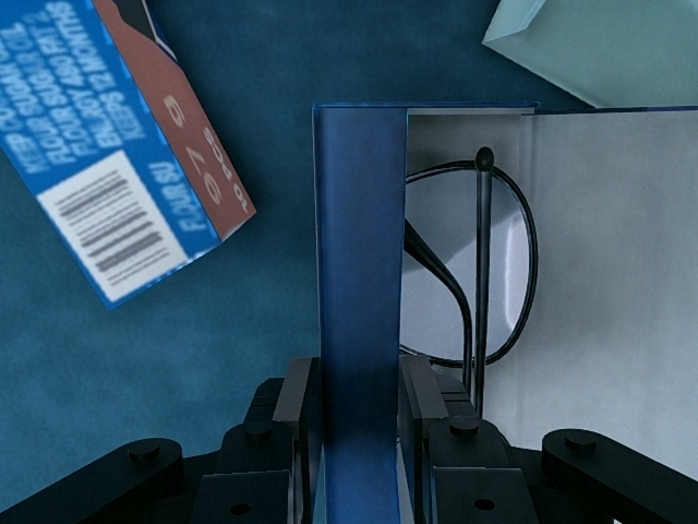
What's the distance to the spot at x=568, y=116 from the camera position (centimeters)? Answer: Maybe 16.6cm.
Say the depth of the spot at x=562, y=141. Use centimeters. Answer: 16.7cm from the camera.
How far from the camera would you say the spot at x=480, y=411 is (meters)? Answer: Estimated at 0.166m.
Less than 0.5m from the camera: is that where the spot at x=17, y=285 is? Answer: yep
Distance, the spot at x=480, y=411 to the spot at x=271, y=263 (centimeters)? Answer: My estimate is 11.4cm.
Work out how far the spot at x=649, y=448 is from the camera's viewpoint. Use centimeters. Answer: It's 18.5cm away.
